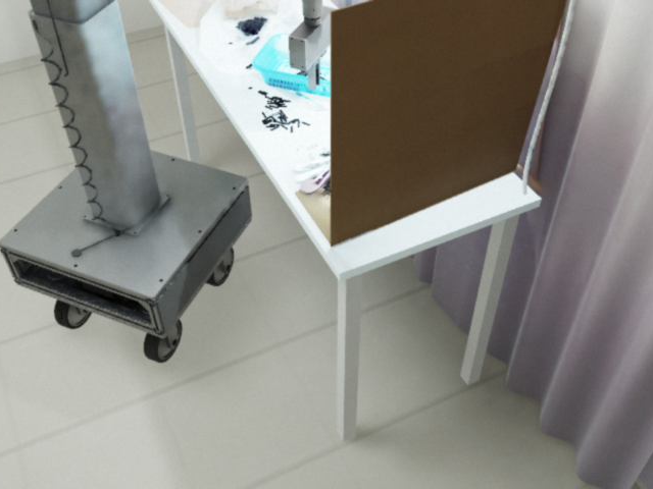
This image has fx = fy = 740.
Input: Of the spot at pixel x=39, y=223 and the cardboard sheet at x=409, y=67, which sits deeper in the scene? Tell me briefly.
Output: The spot at pixel x=39, y=223, by depth.
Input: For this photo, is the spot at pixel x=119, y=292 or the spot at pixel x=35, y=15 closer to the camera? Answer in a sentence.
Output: It looks like the spot at pixel x=35, y=15 is nearer.
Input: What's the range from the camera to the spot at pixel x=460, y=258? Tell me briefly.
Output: Maybe 2.16 m.
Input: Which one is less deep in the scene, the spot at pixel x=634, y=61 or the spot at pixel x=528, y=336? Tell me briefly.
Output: Looks like the spot at pixel x=634, y=61.
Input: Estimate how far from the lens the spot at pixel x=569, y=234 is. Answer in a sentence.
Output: Its depth is about 1.69 m.
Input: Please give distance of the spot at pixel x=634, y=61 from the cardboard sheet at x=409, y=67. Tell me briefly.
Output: Estimated: 0.41 m.
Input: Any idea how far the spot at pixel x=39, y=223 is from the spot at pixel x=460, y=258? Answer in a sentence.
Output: I'd say 1.22 m.
